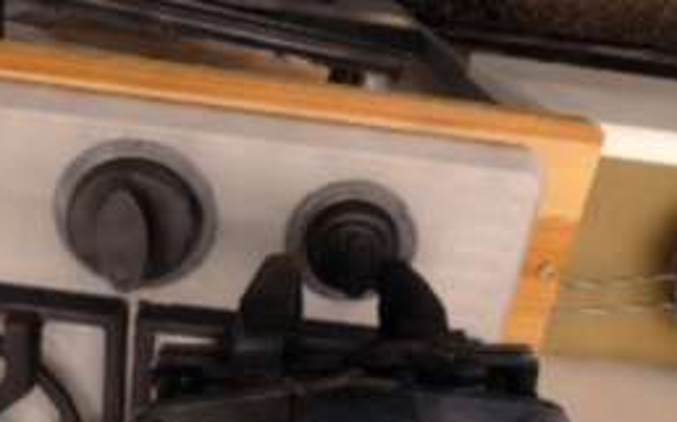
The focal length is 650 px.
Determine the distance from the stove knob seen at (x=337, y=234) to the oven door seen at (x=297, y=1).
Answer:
38.5cm.
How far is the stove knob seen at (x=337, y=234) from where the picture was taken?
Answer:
22.2cm.
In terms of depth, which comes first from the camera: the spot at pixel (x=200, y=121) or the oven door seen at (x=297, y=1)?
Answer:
The spot at pixel (x=200, y=121).
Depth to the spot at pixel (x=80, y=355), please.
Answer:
25.4cm.
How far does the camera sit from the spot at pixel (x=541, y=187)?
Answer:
23.7cm.
